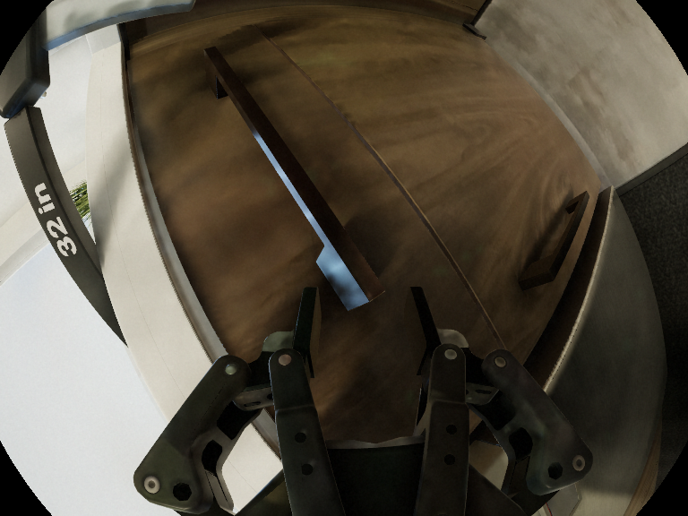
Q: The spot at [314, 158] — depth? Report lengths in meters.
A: Around 0.174 meters.
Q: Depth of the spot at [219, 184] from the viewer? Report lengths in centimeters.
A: Its depth is about 14.9 centimeters.
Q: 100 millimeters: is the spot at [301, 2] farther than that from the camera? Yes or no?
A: yes
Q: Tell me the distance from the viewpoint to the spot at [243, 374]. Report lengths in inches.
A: Maybe 3.1 inches.
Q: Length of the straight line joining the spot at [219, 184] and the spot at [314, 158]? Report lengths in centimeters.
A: About 6.6 centimeters, straight-line.
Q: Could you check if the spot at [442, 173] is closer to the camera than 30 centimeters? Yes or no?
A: yes
